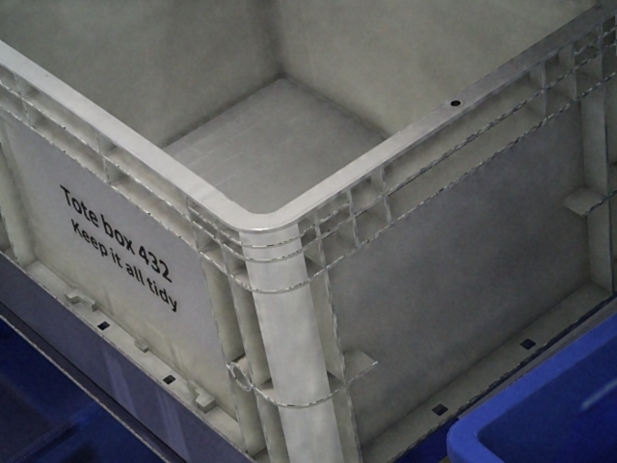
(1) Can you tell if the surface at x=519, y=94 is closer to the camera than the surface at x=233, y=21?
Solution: yes
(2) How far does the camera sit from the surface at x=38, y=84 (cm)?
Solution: 109.1
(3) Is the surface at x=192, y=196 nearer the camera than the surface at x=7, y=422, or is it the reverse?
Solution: surface at x=192, y=196
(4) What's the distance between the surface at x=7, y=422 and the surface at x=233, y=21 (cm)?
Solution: 76.8
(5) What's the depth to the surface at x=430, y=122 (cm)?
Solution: 100.5
